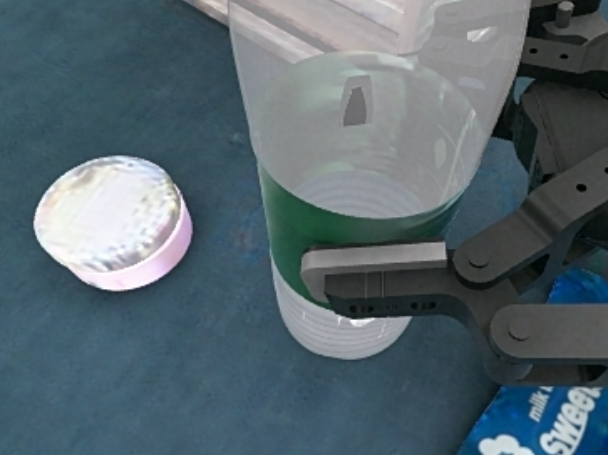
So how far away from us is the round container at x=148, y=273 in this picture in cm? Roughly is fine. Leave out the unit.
23
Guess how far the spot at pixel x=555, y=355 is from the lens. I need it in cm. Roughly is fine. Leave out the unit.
9
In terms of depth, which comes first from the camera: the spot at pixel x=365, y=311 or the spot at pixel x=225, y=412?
spot at pixel x=365, y=311
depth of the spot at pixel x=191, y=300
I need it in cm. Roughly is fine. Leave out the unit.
24
